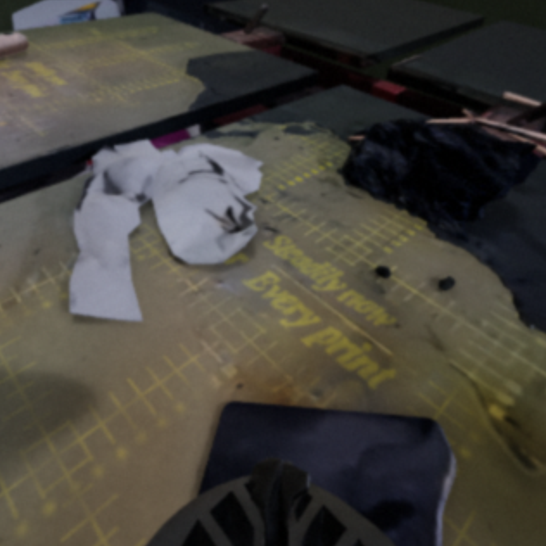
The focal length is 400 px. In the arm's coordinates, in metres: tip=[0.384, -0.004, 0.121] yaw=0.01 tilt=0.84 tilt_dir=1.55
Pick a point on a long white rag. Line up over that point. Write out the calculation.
Long white rag: pixel (99, 258)
Spot straight below the gripper: (259, 539)
Offset right in the image ≈ -0.107 m
Offset up in the image ≈ 0.138 m
Image right, in the arm's axes = (cos(yaw), sin(yaw)) = (cos(0.01), sin(0.01)) = (1.000, 0.010)
Image up, in the arm's axes = (-sin(yaw), cos(yaw)) = (-0.010, 1.000)
Move = offset right × image right + offset up × image up = -0.107 × (1.000, 0.010) + 0.138 × (-0.010, 1.000) = (-0.108, 0.137) m
Goal = tip + move = (0.384, -0.004) + (-0.108, 0.137) = (0.276, 0.133) m
Distance to move = √((-0.108)² + 0.137²) = 0.174 m
Lined up already (within 0.02 m)? 0.174 ≥ 0.02, so no
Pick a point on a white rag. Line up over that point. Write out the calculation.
White rag: pixel (189, 189)
Spot straight below the gripper: (259, 539)
Offset right in the image ≈ -0.064 m
Offset up in the image ≈ 0.208 m
Image right, in the arm's axes = (cos(yaw), sin(yaw)) = (cos(0.01), sin(0.01)) = (1.000, 0.010)
Image up, in the arm's axes = (-sin(yaw), cos(yaw)) = (-0.010, 1.000)
Move = offset right × image right + offset up × image up = -0.064 × (1.000, 0.010) + 0.208 × (-0.010, 1.000) = (-0.066, 0.207) m
Goal = tip + move = (0.384, -0.004) + (-0.066, 0.207) = (0.318, 0.203) m
Distance to move = √((-0.066)² + 0.207²) = 0.217 m
Lined up already (within 0.02 m)? 0.217 ≥ 0.02, so no
